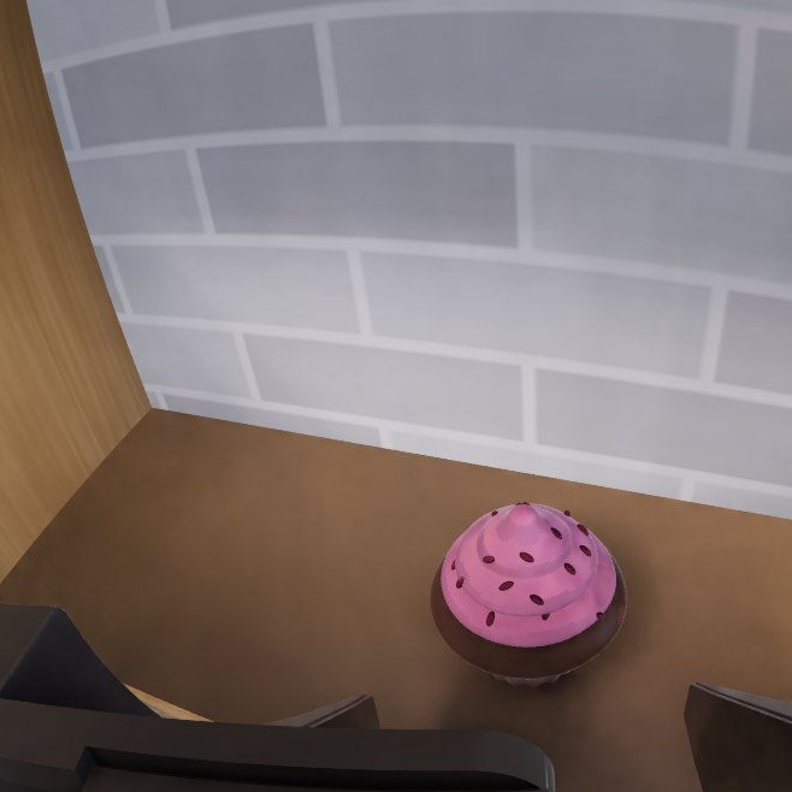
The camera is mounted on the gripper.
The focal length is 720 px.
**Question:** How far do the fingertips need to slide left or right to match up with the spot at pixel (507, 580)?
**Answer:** 0.2 in to the left

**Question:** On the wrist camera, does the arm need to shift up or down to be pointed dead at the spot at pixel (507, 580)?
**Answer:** up

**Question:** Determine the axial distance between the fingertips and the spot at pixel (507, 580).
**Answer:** around 0.9 in

